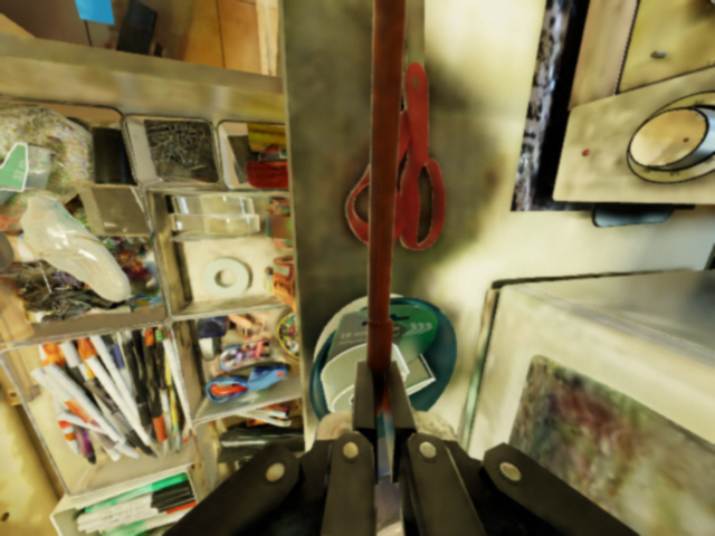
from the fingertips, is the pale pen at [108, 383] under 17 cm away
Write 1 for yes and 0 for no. 0
